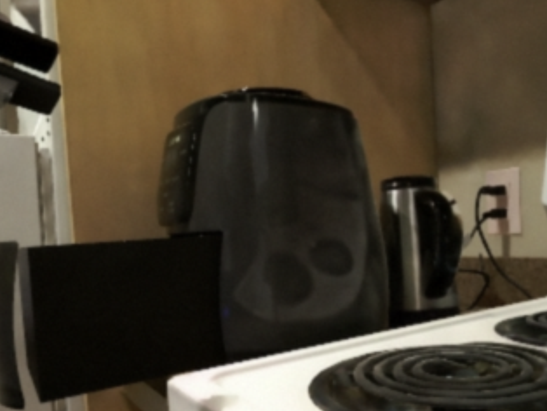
<question>Say the depth of the stove coil located at (439, 392). Measure in centimetres. A rough figure will do.</question>
<answer>33 cm</answer>
<question>What depth does the camera see the black air fryer located at (305, 204) at in centimetres? A rough figure will do.</question>
<answer>58 cm</answer>
<question>What distance separates the surface at (195, 40) from the camera in centimetres? A rough figure will do.</question>
<answer>82 cm</answer>
<question>Depth of the surface at (281, 84) from the viewer in centimetres? A rough figure will do.</question>
<answer>89 cm</answer>
